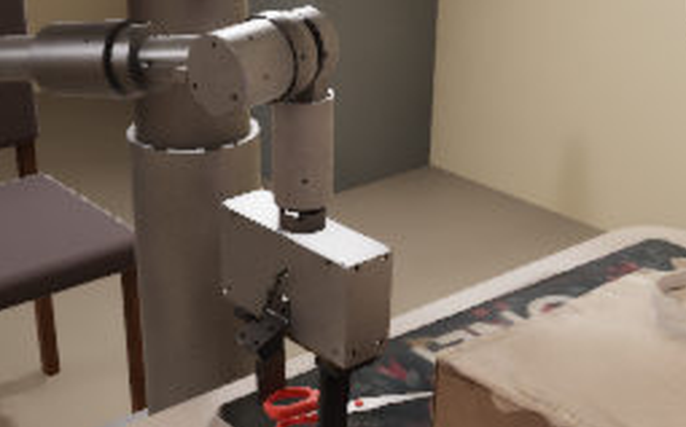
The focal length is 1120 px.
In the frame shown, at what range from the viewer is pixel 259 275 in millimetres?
854

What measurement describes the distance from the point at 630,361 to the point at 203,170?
1.984 ft

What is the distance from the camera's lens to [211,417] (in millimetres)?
953

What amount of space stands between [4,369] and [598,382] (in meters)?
1.899

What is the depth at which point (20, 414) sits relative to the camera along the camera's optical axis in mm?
2248

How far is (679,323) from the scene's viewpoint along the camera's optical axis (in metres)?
0.829

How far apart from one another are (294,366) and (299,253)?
25.5 centimetres

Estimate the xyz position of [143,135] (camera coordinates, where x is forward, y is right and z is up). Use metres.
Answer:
(1.276, -0.229, 0.090)

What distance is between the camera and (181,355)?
4.450 feet

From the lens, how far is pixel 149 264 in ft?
4.356

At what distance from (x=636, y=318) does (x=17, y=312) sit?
2.060 metres

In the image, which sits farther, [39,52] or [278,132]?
[39,52]

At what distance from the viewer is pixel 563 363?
79.6 centimetres

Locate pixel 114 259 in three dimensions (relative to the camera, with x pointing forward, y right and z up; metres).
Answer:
(1.889, -0.392, -0.078)

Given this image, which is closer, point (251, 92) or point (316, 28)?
point (251, 92)

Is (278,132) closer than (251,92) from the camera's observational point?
No

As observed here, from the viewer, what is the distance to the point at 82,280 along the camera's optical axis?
1.860 m

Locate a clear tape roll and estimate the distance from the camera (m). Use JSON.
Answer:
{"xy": [676, 328], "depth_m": 0.831}
